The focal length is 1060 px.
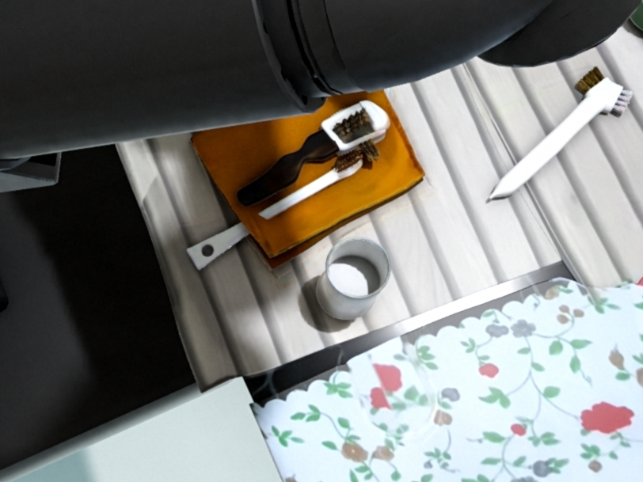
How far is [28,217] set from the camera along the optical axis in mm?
1526

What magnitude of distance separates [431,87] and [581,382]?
308 mm

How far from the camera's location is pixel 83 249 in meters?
1.517

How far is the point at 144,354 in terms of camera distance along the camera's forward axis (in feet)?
4.876

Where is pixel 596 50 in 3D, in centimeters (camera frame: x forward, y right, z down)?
(103.3, 26.3, -18.2)

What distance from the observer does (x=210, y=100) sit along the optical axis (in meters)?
0.377

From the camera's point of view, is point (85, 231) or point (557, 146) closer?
point (557, 146)

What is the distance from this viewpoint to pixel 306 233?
967 mm

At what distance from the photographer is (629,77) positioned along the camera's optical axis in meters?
1.028

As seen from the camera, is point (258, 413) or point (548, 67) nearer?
point (258, 413)

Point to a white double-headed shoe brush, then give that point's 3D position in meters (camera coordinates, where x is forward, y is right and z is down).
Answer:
(597, 88), at (1.007, 0.257, -0.142)

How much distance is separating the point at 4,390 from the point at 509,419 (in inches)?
31.74

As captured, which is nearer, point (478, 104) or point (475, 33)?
point (475, 33)

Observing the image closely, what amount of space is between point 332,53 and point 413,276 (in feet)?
2.075

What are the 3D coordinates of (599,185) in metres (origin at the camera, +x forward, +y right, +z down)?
(1.002, 0.259, -0.051)

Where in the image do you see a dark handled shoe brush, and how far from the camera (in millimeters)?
(338,132), 980 millimeters

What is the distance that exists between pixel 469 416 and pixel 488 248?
0.510 feet

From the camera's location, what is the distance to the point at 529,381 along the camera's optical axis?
0.955 meters

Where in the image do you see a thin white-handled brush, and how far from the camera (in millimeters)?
[340,170], 980 millimeters

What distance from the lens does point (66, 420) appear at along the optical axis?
1.462 m
